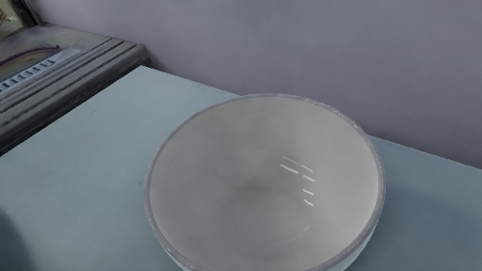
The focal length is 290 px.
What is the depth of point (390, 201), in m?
0.194
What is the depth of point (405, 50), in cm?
22.7
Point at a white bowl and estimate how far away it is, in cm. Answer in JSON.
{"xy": [237, 192], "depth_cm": 20.2}
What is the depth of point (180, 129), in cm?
17.6
